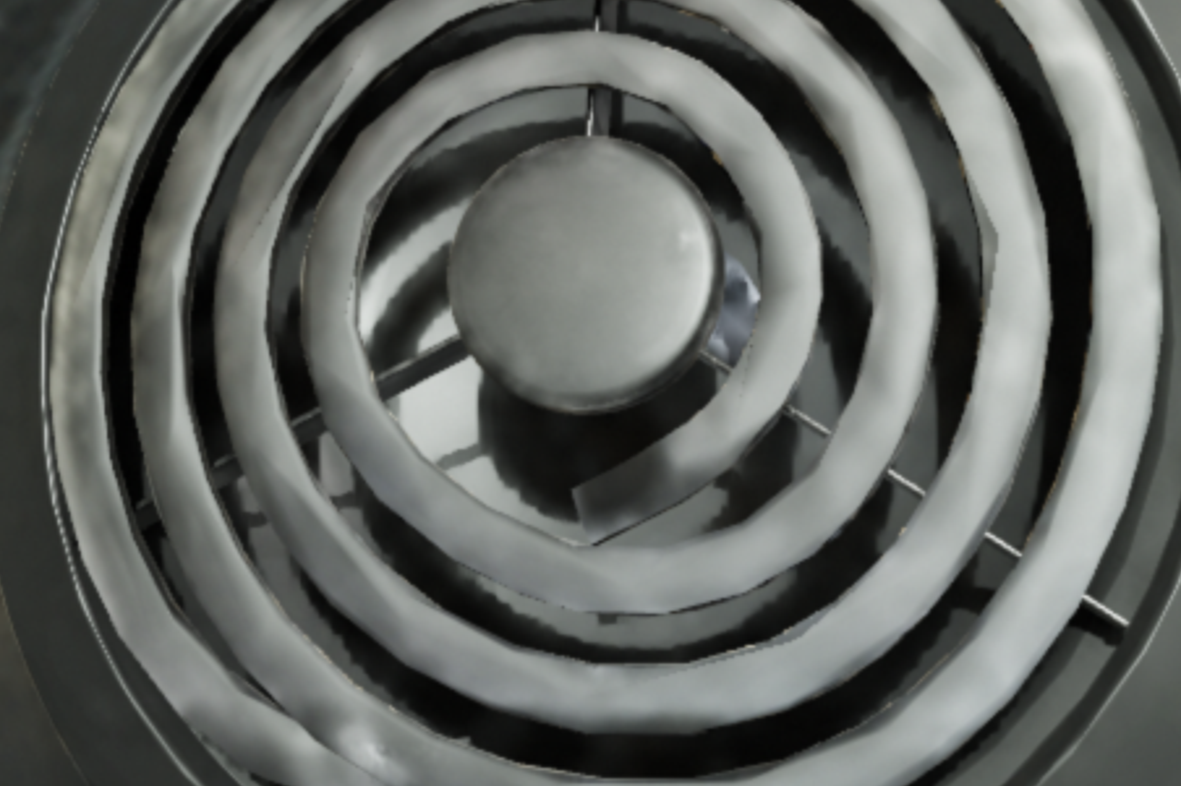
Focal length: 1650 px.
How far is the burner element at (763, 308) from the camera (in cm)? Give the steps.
Real size ≈ 14.7 cm
Endpoints: (65, 232), (1159, 351)
Apparent size = √((1159 − 65)² + (351 − 232)²) = 1100 px
Distance from the camera = focal length × real size ÷ apparent size = 1650 × 14.7 ÷ 1100 = 22.1 cm
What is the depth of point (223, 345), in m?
0.224
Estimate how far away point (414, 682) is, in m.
0.242
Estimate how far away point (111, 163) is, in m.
0.236
